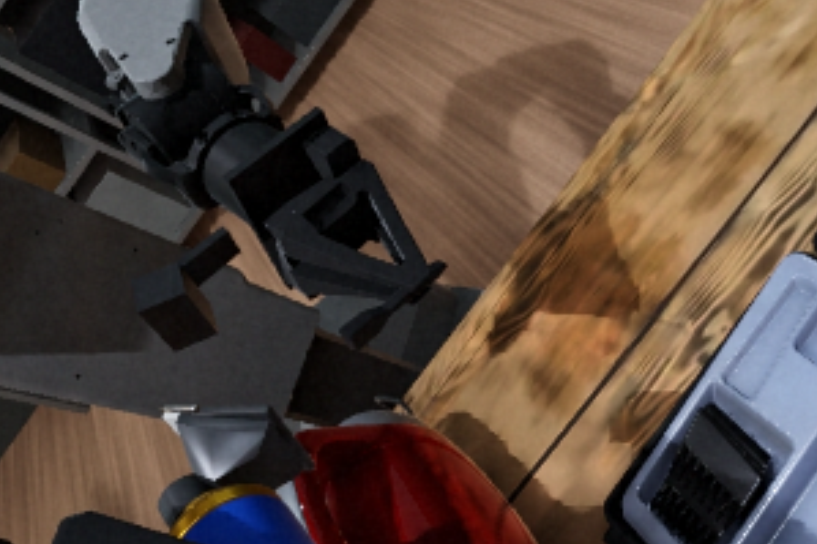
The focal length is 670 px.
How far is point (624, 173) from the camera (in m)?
0.580
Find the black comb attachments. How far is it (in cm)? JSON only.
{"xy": [709, 452], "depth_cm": 39.8}
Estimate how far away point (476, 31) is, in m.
2.077
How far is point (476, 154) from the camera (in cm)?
184.2
